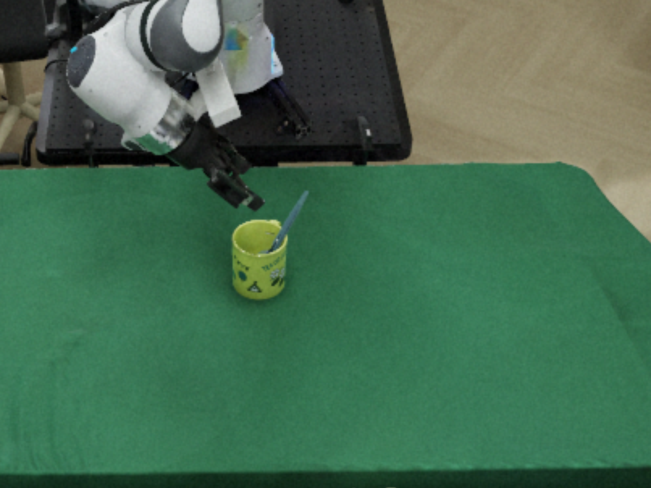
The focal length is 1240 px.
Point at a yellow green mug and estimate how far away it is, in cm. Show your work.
Position in the image: (270, 275)
Opposite edges: (260, 219), (260, 298)
Apparent span = 298 - 219 = 79 px
Real span: about 12.5 cm
Distance = focal length * real span / apparent span = 1240 * 12.5 / 79 = 196.2 cm
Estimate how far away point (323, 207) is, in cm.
211.7
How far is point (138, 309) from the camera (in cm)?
194.4
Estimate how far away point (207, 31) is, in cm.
159.5
